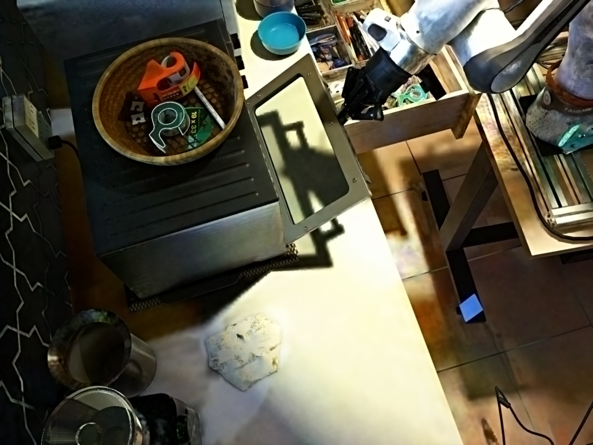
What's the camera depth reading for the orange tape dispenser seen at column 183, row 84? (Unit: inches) Approx. 34.1 in
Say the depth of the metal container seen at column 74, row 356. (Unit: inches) Approx. 34.2 in
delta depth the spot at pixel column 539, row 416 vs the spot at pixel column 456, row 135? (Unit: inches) Approx. 13.2 in
